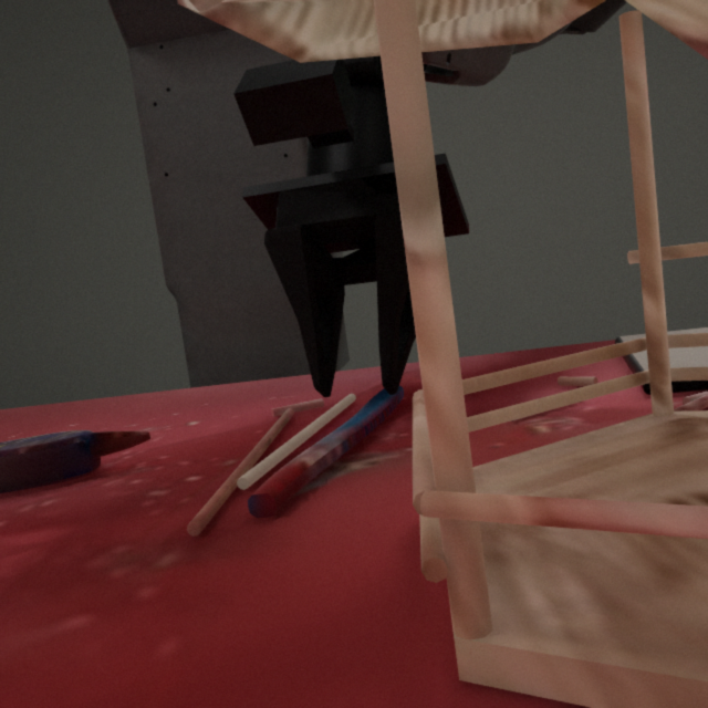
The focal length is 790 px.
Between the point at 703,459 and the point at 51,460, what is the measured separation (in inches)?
9.93

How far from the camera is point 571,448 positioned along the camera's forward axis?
253mm

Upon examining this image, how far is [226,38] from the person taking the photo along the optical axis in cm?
84.4

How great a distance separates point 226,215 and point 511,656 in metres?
0.781

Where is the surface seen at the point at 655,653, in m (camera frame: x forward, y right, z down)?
(0.126, 0.048, 0.047)

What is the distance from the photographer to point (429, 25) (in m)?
0.276

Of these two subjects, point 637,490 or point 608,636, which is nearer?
point 608,636

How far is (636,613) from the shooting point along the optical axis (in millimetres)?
139

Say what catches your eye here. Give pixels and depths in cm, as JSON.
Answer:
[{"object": "long thin wooden stick", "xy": [261, 466], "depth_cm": 30.2}, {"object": "large beige stick pavilion", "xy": [582, 620], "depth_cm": 14.0}, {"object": "long blue rod", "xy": [262, 507], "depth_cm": 25.0}, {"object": "blue glue gun", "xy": [41, 453], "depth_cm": 33.3}]

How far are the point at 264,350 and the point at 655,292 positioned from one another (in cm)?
64.3

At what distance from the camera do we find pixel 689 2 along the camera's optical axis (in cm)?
28.8

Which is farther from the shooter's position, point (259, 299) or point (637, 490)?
point (259, 299)

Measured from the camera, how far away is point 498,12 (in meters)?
0.286

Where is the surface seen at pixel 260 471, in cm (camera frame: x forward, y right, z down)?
(29.8, -3.5, 4.4)

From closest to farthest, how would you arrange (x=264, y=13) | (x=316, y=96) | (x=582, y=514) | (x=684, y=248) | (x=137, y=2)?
(x=582, y=514) < (x=264, y=13) < (x=684, y=248) < (x=316, y=96) < (x=137, y=2)

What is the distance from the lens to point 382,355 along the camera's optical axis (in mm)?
362

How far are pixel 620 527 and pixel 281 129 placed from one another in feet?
0.830

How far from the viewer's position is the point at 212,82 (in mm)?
852
